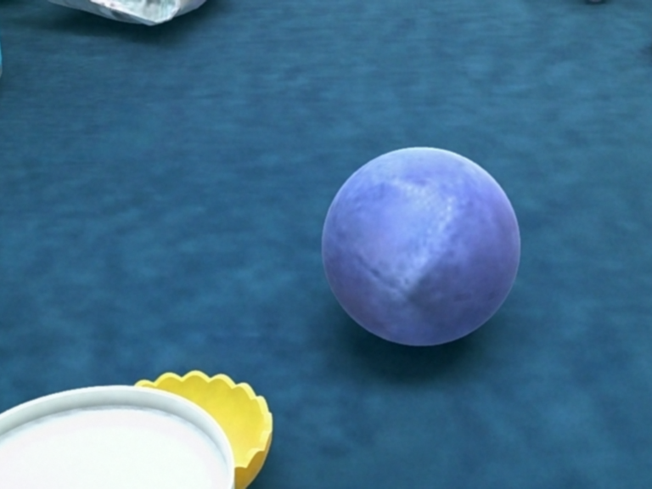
(1) Give me the depth of the purple ball at (391, 264). A rough figure will do.
Solution: Looks like 37 cm.
(2) Give me the depth of the point at (412, 249). A rough figure will do.
Solution: Looks like 37 cm.
(3) Give me the depth of the point at (376, 269). A rough figure will do.
Solution: Looks like 38 cm.
